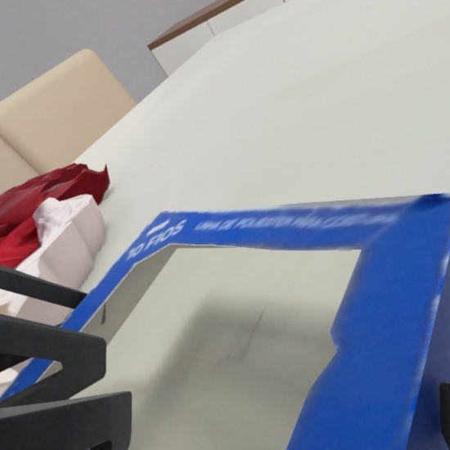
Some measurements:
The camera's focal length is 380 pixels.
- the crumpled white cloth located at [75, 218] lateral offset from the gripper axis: left 8.6 inches
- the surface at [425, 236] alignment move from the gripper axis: right 2.1 inches / up 1.9 inches
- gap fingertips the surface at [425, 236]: 3.0 inches
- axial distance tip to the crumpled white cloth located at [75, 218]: 12.7 inches
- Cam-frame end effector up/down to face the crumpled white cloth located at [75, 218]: up
